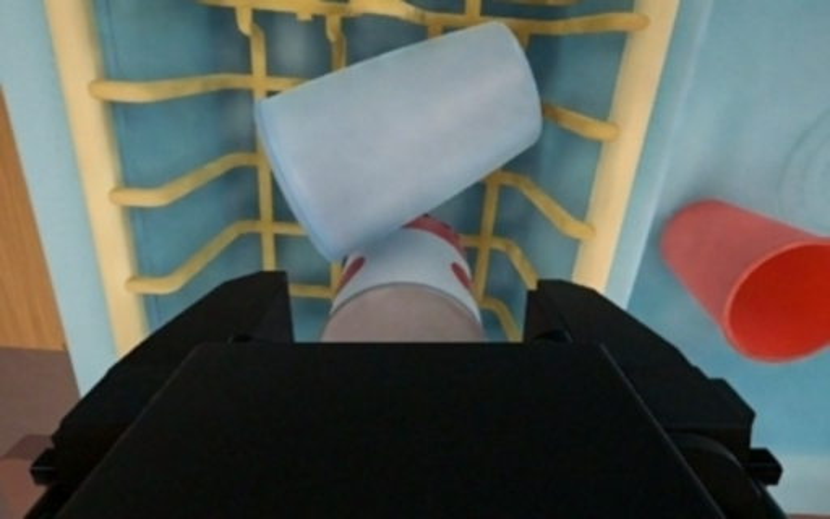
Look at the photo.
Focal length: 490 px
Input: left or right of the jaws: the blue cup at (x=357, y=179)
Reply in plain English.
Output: To grasp the blue cup at (x=357, y=179), the jaws have to slide left.
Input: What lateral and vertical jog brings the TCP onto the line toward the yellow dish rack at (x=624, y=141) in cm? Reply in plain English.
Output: Lining up the fingers on the yellow dish rack at (x=624, y=141) means moving them 5.0 centimeters right and 3.6 centimeters up.
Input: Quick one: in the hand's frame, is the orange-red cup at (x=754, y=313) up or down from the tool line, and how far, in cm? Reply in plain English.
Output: In the tool frame, the vertical correction needed to align with the orange-red cup at (x=754, y=313) is 2.8 centimeters down.
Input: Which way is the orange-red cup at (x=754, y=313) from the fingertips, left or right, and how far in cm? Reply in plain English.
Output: The sideways correction needed to align the end effector with the orange-red cup at (x=754, y=313) is 11.8 centimeters right.
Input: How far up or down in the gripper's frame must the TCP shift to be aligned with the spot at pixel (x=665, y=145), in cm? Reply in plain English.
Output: The up/down offset of the spot at pixel (x=665, y=145) from the tool axis, in the gripper's frame, is 3.4 centimeters up.
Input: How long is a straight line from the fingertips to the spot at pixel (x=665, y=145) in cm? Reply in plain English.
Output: Measured at the fingertips, my distance to the spot at pixel (x=665, y=145) is 7.6 centimeters.
